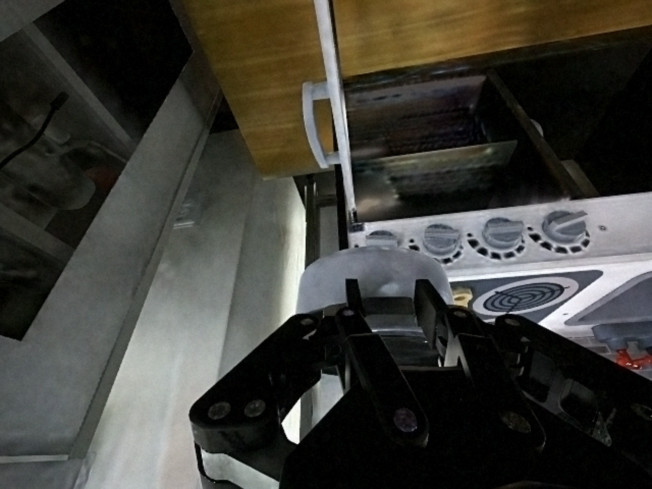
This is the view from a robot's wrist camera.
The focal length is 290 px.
Need to know the nearer one: the red tap handle near <636, 364> or the hob knob near <492, 235>. -> The hob knob
Is it the case that the sink basin near <639, 289> is closer to the camera than the spot at pixel <519, 391>? -> Nope
Please report the distance between the lens and the spot at pixel <530, 335>. I need it in cm. -> 10.6 centimetres
how far away is the spot at pixel <388, 484> from the camera in this shot
I need it in cm. -> 5.9 centimetres
Can you tell how much farther the camera is from the spot at pixel <562, 220> than from the spot at pixel <397, 431>, in cm? -> 26.2 centimetres
how far is the sink basin near <639, 289> from the spot at pixel <562, 220> in real life
I need it in cm. -> 27.6 centimetres
Which one is more distant from the lens: the spot at pixel <231, 459> or the spot at pixel <551, 386>? -> The spot at pixel <551, 386>
